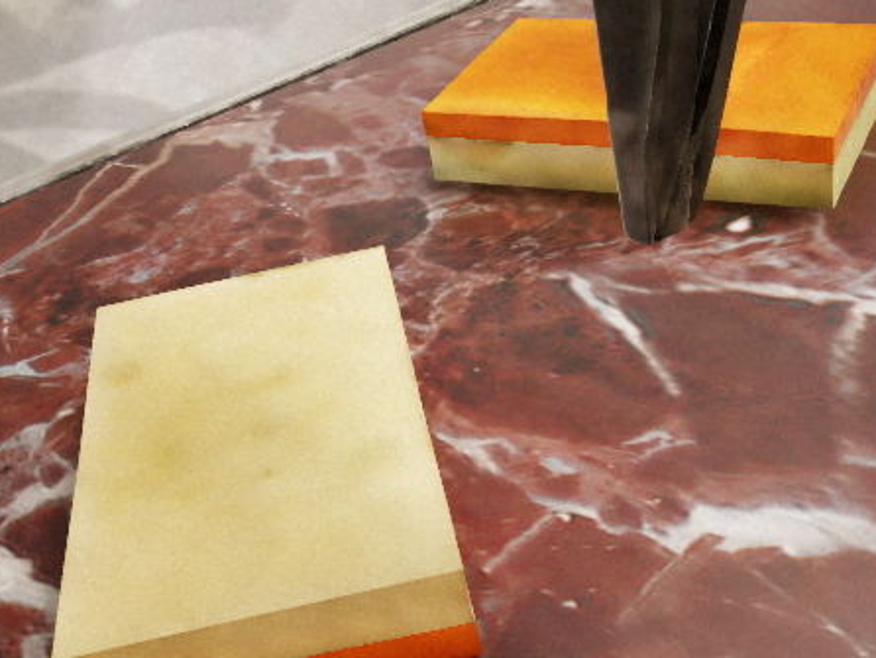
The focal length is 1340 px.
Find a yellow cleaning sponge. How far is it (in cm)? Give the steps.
Location: (287, 470)
Edge pixels: (68, 531), (431, 448)
Size in pixels = √((431 − 68)² + (531 − 448)²) = 372 px
Actual size ≈ 6.8 cm
Depth = focal length × actual size / size in pixels = 1340 × 6.8 / 372 = 24.5 cm
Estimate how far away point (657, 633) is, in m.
0.231
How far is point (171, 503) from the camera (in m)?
0.249
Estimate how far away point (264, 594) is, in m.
0.224
